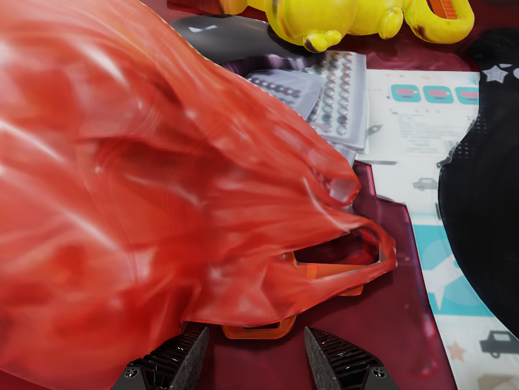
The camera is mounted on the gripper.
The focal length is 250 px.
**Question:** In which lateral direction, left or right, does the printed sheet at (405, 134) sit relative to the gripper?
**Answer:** Looks like right.

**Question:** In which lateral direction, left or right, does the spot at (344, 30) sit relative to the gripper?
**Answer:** Looks like right.

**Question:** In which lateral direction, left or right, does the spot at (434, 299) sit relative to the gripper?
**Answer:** Looks like right.

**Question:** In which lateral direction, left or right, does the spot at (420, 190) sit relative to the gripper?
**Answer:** Looks like right.

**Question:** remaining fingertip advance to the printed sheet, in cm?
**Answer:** About 7.4 cm.

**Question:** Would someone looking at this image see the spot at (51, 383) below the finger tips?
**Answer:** Yes.

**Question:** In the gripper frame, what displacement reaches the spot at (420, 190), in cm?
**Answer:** It's 14.0 cm to the right, 9.3 cm up and 4.9 cm forward.

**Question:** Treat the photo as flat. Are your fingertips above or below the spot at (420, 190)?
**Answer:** The fingertips appear below the spot at (420, 190) in the photo.

